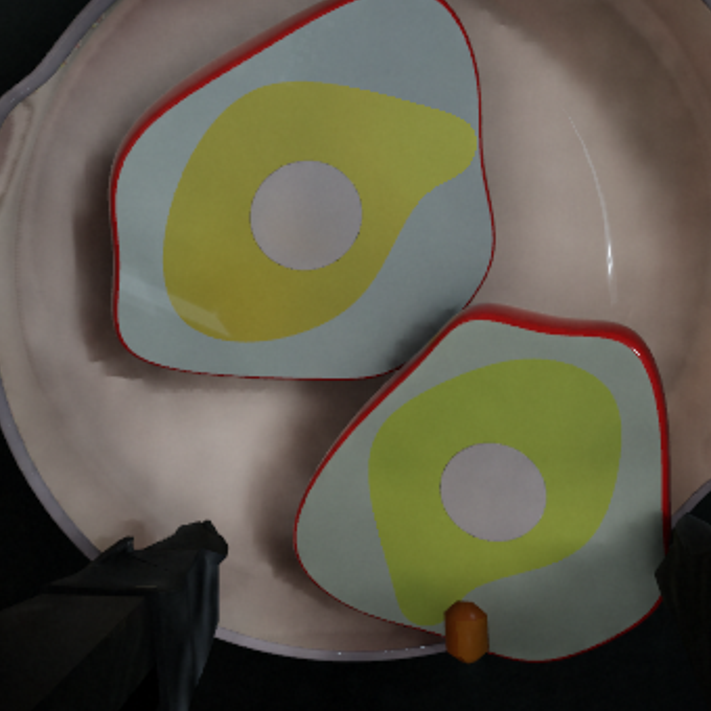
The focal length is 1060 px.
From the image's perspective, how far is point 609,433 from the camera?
0.477ft

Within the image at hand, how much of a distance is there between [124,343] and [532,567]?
0.067 m

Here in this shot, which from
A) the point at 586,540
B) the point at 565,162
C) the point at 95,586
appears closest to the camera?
the point at 95,586

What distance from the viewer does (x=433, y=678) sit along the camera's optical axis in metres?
0.222

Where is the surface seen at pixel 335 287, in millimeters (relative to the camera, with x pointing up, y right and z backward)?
(10, -3, -153)

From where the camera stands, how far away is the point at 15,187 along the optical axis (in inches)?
5.55

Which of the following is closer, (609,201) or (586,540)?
(586,540)

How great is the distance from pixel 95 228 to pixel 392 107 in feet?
0.161

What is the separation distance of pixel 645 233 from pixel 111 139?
0.288ft

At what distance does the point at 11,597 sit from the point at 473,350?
0.102 meters

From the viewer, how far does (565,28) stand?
0.161 metres

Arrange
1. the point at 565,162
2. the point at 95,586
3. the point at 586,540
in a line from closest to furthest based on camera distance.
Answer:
the point at 95,586
the point at 586,540
the point at 565,162

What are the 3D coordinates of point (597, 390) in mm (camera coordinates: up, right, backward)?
(-5, 33, -144)

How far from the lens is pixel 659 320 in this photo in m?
0.182

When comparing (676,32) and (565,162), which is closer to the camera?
(676,32)

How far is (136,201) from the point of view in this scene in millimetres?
143

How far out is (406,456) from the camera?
0.155 metres

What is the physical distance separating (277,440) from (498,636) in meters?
0.051

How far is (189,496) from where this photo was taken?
0.579ft

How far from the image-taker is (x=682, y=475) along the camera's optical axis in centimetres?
17.2

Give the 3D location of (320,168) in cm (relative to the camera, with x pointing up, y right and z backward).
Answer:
(2.6, -0.5, -14.6)

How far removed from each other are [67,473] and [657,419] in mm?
84
